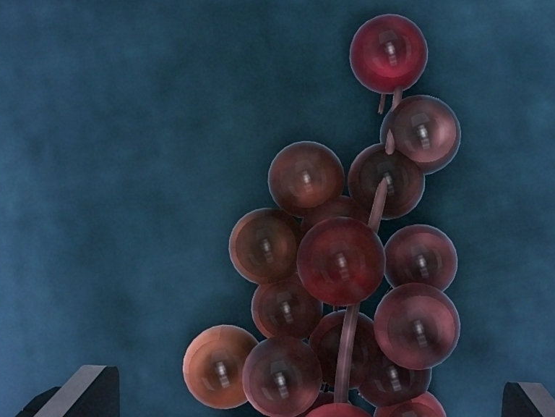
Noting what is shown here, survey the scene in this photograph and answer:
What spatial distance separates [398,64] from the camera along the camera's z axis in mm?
155

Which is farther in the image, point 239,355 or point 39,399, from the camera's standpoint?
point 239,355

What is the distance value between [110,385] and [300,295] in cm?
4.8

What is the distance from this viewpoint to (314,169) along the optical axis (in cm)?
15.4

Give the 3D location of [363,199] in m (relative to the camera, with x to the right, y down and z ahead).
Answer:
(0.021, -0.002, 0.156)

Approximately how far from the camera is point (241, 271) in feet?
0.514

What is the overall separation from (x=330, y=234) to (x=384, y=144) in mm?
35

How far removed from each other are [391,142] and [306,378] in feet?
0.195

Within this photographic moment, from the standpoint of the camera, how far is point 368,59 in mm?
156

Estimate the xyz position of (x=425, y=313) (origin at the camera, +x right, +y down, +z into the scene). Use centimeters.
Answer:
(3.2, 2.3, 13.8)

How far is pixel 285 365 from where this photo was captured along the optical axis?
0.142 meters

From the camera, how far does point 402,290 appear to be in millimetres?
144

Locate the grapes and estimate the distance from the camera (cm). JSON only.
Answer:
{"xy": [345, 361], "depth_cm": 14.3}

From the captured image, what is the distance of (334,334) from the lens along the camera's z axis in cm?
15.3

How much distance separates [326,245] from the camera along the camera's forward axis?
0.438 feet

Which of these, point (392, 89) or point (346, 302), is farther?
point (392, 89)

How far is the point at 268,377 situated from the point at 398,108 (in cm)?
7.2
